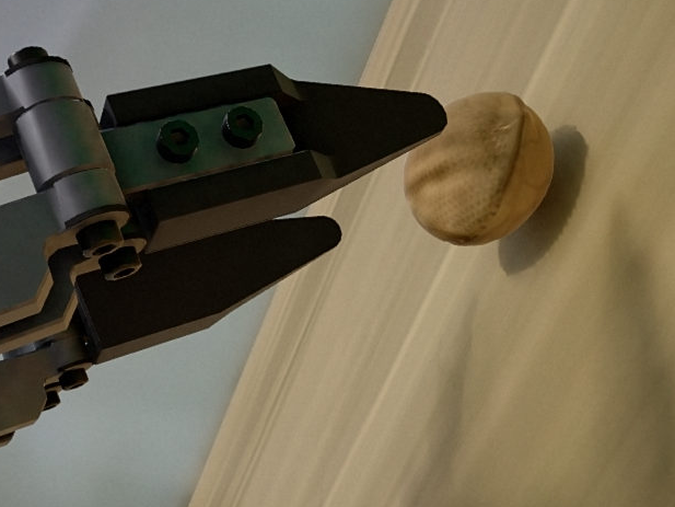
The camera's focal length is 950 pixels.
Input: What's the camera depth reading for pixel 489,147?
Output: Approx. 18.8cm.
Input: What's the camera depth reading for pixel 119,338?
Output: Approx. 18.9cm.
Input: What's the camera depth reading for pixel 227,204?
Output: Approx. 13.4cm.
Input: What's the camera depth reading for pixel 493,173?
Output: Approx. 18.8cm.
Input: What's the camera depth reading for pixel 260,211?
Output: Approx. 14.4cm.
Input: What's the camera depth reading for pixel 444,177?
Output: Approx. 19.3cm.
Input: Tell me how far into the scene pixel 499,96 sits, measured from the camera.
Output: Approx. 19.5cm.
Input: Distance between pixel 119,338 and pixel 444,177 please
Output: Approx. 7.3cm.
